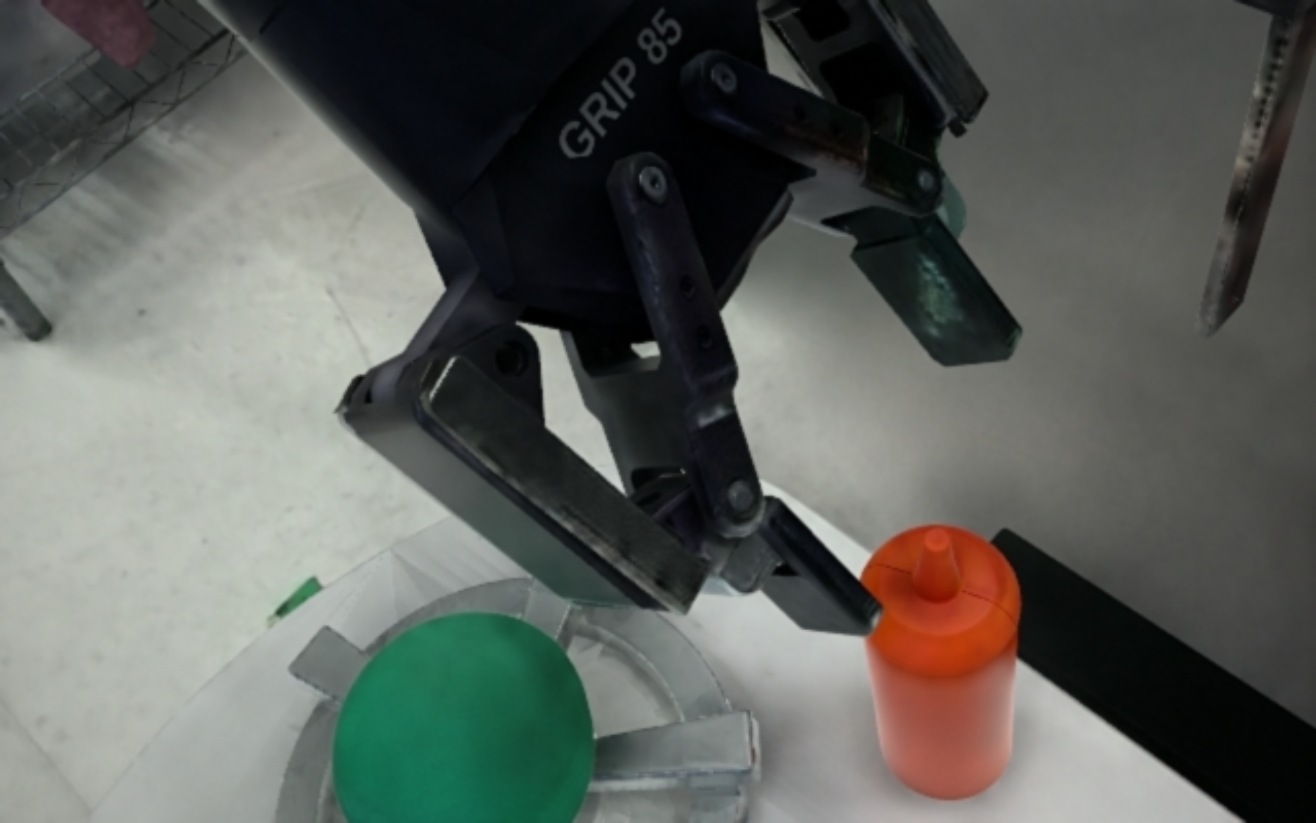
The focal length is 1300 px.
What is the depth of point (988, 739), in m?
0.312
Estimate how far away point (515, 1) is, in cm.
18.8
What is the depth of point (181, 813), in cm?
37.9
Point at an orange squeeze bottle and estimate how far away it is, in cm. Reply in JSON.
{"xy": [969, 741], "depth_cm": 30.8}
